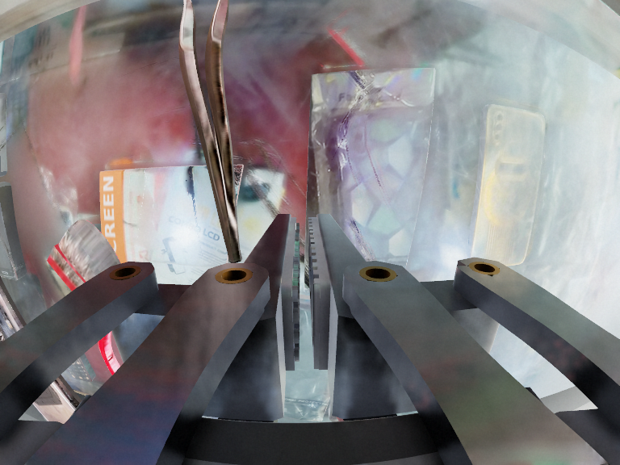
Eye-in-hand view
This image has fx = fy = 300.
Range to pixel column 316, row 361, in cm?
approx. 6.2 centimeters
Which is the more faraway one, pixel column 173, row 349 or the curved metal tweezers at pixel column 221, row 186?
the curved metal tweezers at pixel column 221, row 186
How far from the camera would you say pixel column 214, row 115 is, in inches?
approx. 3.8 inches
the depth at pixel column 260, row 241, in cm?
approx. 7.7 centimeters
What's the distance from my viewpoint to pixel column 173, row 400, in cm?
approx. 2.1 centimeters
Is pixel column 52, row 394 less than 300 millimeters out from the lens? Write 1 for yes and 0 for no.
1
